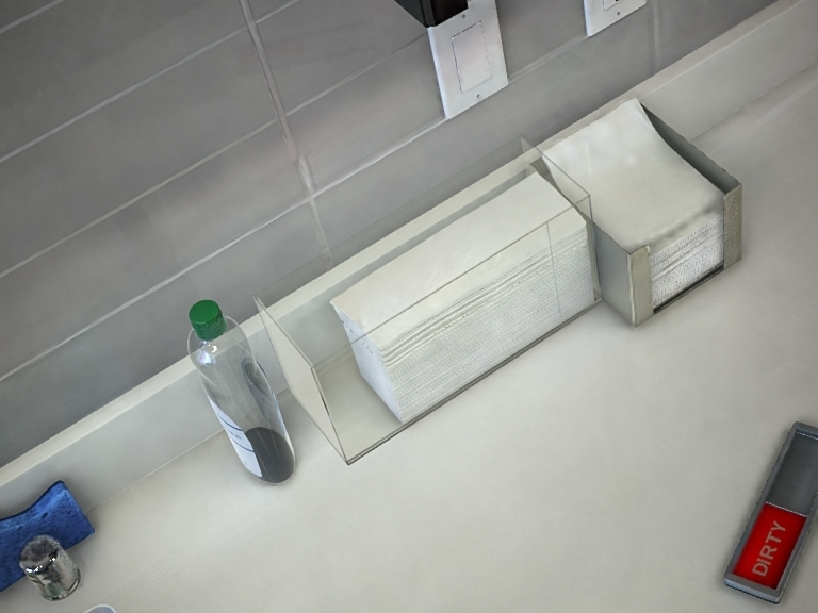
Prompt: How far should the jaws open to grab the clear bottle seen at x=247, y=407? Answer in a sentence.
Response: The real-world width of the clear bottle seen at x=247, y=407 is close to 0.2 ft.

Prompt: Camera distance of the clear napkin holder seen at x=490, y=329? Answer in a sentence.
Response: From the lens, the clear napkin holder seen at x=490, y=329 is about 4.5 ft away.

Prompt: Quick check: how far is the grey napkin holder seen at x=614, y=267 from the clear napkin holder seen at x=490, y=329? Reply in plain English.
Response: Straight-line distance, the grey napkin holder seen at x=614, y=267 to the clear napkin holder seen at x=490, y=329: 0.4 ft.

